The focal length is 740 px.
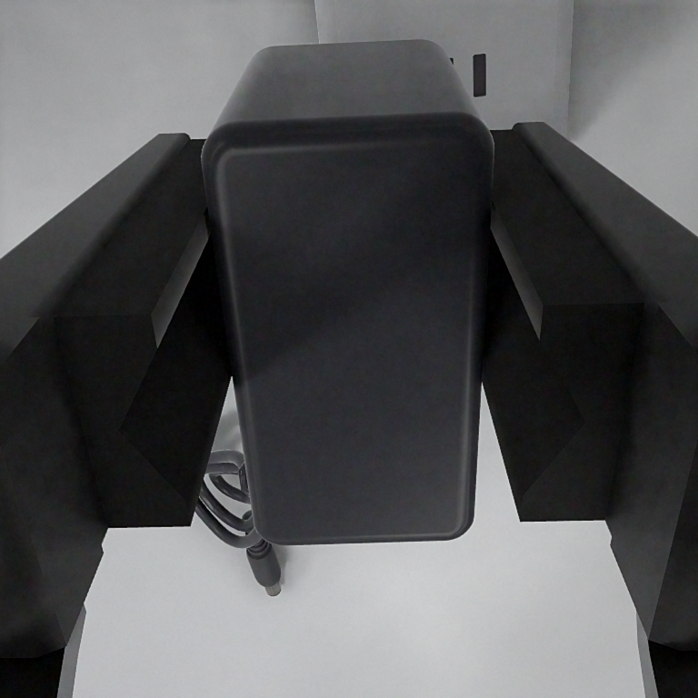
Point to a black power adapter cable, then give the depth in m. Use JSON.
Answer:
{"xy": [257, 553], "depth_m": 0.241}

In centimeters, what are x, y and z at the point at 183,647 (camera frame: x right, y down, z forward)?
(-6.4, 11.4, 28.5)

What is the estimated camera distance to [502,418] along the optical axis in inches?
2.93

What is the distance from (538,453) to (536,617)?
0.778ft

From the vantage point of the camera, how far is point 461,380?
0.278 ft

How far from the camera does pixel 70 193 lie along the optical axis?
0.195 m

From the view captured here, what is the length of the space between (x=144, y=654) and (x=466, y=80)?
0.242 metres

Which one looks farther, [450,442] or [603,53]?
[603,53]

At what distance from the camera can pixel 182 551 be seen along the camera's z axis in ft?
0.852

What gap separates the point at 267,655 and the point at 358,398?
233mm

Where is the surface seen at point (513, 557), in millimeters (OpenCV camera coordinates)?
(58, 73, 262)

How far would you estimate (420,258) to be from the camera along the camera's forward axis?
0.077 meters

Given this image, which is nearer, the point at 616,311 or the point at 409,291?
the point at 616,311

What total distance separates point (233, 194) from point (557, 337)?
35mm

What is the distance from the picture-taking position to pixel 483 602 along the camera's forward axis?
27.3 cm

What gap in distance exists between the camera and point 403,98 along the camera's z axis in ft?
0.254

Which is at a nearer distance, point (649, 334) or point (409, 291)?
point (649, 334)

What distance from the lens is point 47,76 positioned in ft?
0.592
